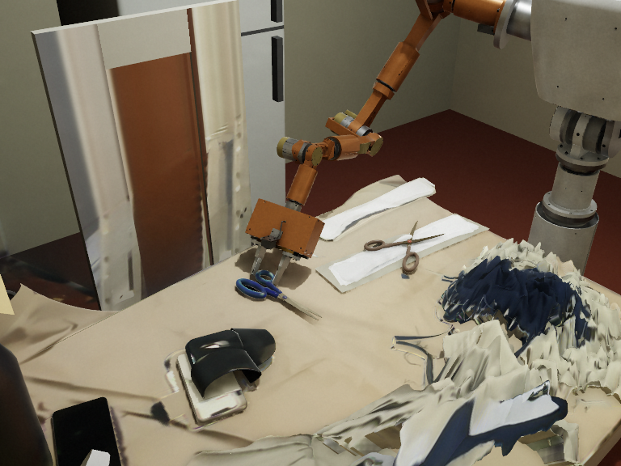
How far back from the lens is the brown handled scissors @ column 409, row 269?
1.38 m
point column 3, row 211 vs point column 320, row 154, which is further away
point column 3, row 211
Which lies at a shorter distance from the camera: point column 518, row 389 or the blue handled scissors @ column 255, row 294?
point column 518, row 389
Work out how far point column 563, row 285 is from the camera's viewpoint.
1.20 m
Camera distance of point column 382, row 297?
1.32 m
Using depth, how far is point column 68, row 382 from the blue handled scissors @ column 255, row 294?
0.40 m
